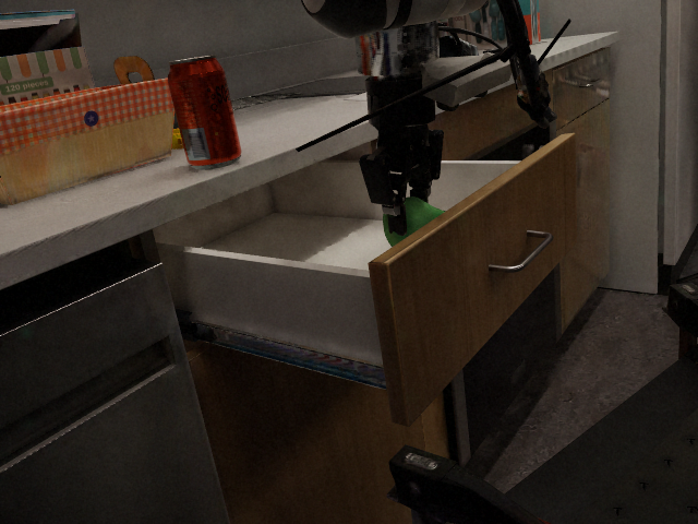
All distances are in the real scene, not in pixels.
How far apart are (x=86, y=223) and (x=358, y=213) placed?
0.51 m

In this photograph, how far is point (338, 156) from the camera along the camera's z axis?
1.02m

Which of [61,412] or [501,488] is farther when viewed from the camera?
[501,488]

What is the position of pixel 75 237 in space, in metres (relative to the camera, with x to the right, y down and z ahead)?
(-0.246, -0.022, 0.564)

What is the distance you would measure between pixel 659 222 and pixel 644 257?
130 mm

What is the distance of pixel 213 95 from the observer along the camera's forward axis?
69.8cm

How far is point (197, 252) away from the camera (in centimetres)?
66.3

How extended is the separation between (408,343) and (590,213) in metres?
1.54

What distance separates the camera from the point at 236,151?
2.401 feet

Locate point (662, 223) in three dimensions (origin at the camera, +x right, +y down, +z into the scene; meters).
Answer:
(1.013, -0.125, 2.025)

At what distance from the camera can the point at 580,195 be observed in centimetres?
178.8

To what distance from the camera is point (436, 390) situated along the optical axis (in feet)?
1.84

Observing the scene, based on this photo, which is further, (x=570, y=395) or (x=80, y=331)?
(x=570, y=395)

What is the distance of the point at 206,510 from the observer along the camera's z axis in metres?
0.72

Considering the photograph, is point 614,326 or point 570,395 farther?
point 614,326

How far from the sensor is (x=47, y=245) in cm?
54.4

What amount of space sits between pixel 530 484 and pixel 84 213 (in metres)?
0.47
